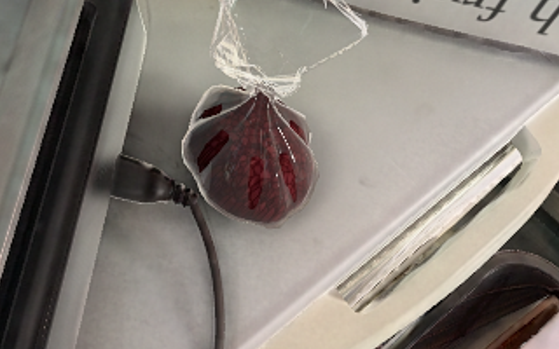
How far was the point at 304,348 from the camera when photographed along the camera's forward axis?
31.4 cm

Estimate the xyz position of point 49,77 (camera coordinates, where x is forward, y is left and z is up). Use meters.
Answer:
(0.194, 0.076, 0.032)

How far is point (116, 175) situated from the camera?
0.278 metres

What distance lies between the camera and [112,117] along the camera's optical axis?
26.0cm

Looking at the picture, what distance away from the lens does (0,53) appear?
215 millimetres

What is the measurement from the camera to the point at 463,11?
15.26 inches

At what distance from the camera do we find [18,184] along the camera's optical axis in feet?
0.573

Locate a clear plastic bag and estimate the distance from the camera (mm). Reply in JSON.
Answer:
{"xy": [268, 154], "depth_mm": 285}

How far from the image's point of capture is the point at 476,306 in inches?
19.62

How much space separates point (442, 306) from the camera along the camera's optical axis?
0.400 m
